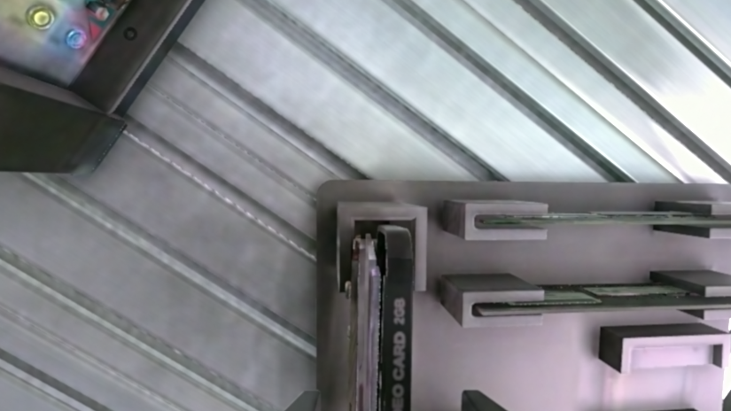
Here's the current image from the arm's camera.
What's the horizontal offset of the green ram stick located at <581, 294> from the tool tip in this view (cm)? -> 9.1 cm right.
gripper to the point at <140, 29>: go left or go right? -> Left.
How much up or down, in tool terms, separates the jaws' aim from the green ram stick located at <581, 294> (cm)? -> 0.9 cm up.
